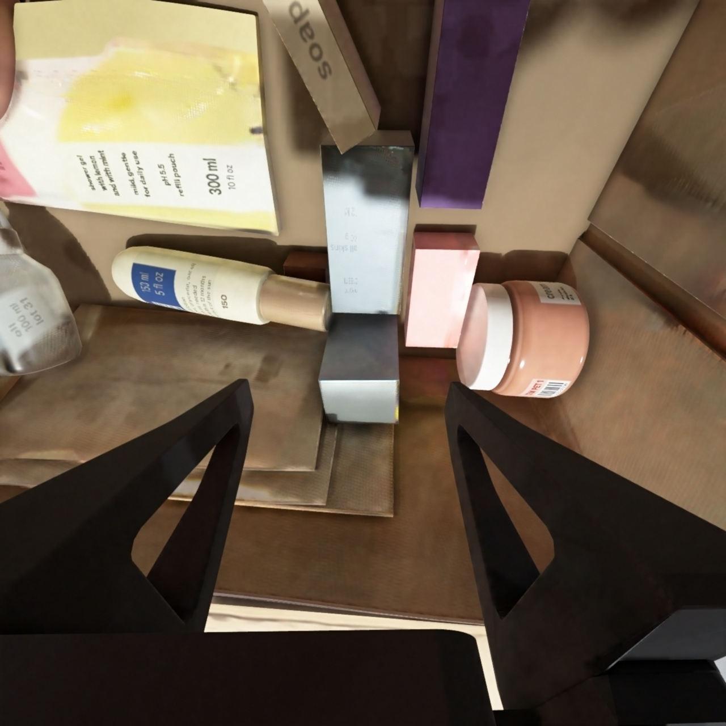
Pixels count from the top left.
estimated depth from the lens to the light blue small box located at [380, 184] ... 192 millimeters
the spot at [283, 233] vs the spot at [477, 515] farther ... the spot at [283, 233]
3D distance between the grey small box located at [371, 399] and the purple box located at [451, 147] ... 156 millimeters
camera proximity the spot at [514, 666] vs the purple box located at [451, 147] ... the spot at [514, 666]
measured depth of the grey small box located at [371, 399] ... 228 millimeters
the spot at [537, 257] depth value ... 270 millimeters
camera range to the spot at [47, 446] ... 227 millimeters
